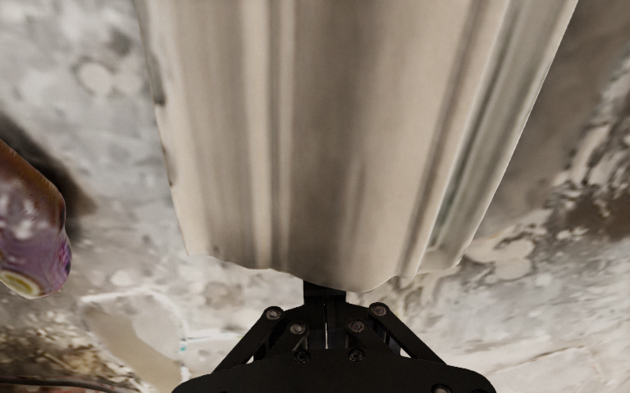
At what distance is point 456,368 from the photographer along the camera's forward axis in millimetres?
129

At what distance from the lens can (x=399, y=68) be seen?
0.101 metres

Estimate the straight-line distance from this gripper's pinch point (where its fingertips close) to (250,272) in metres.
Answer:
0.032

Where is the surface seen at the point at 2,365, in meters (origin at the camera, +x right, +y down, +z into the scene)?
(-0.170, 0.092, 0.242)

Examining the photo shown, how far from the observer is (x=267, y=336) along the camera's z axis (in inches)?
5.72

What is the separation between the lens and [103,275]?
19.2 cm

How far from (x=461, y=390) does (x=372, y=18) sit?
0.326 feet

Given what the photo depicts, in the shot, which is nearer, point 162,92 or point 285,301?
point 162,92

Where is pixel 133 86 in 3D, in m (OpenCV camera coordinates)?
(-0.054, -0.033, 0.133)

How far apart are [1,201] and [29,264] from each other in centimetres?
2.7

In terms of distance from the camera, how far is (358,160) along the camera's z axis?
0.386 feet

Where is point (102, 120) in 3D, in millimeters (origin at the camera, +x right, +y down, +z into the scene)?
(-67, -24, 140)

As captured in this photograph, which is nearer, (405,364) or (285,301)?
(405,364)

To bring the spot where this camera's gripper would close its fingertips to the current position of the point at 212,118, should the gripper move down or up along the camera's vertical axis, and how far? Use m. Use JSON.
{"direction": "up", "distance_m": 0.051}

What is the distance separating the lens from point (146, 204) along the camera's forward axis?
0.541 feet

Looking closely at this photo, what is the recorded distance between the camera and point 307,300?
16.1 cm

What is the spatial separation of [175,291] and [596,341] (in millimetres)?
218

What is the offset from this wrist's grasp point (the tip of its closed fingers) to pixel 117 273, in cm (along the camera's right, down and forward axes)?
(-8.8, 0.3, 0.8)

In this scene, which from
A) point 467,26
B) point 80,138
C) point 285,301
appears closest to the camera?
point 467,26

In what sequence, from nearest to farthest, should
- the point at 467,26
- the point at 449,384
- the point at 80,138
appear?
the point at 467,26 < the point at 449,384 < the point at 80,138

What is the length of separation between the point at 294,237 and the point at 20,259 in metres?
0.089

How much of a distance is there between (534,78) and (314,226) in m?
0.074

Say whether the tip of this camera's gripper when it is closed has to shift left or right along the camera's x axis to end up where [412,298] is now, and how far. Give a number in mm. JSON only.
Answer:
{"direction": "right", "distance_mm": 42}

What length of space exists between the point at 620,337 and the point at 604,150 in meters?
0.138

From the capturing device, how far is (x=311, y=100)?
0.361 ft

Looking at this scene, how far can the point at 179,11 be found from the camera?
10.4cm

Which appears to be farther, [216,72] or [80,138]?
[80,138]
